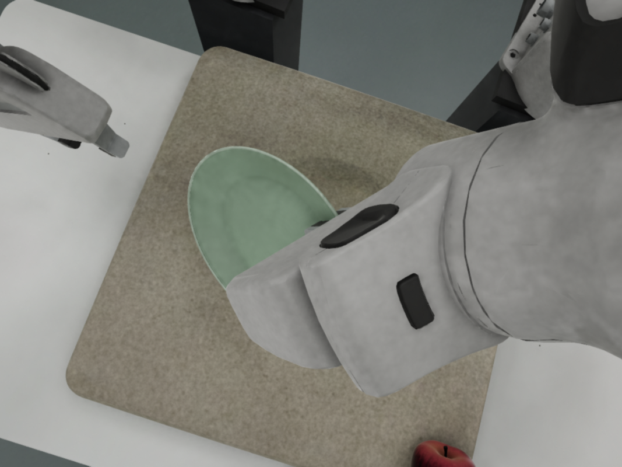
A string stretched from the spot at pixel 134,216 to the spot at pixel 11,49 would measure 23 cm.
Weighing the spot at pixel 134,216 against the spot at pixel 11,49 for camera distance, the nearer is the spot at pixel 11,49.
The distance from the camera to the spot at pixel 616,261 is 10 cm.
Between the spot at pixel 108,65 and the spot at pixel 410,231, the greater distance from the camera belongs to the spot at pixel 108,65.
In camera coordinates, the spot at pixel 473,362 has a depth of 48 cm.
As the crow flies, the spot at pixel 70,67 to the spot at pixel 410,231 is 60 cm.
